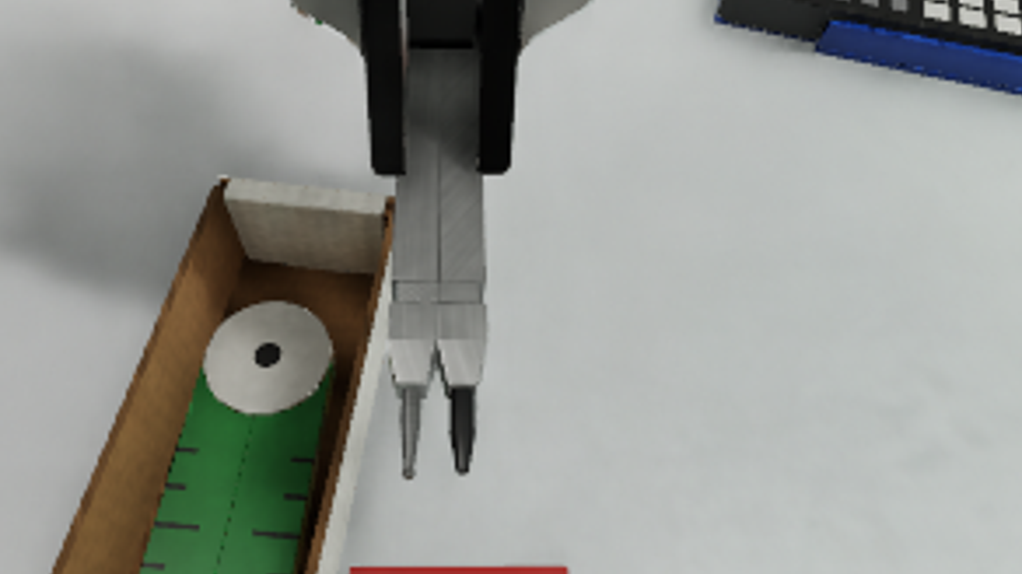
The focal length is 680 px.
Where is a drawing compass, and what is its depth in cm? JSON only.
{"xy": [439, 117], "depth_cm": 13.3}
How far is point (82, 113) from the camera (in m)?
0.268
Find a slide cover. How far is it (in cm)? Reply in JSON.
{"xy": [925, 57], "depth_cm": 27.1}
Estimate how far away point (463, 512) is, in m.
0.187
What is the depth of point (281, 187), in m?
0.204
